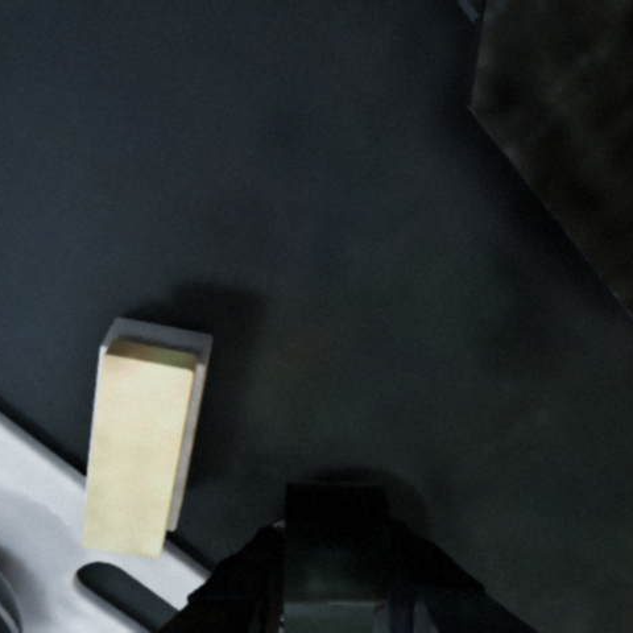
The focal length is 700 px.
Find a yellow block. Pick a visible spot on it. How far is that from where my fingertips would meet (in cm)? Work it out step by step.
Where the fingertips would meet: at (332, 539), depth ≈ 14.9 cm
Yellow block: at (145, 480), depth ≈ 22.2 cm
Forward = object depth - fingertip depth = 22.2 - 14.9 = 7.3 cm
Right of the fingertips ≈ -5.7 cm
Down from the fingertips ≈ 0.5 cm
Distance = sqrt(forward^2 + right^2 + down^2) = sqrt(7.3^2 + (-5.7)^2 + 0.5^2) = 9.3 cm
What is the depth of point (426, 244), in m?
0.22
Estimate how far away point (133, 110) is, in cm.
20.3
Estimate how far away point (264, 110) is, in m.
0.20
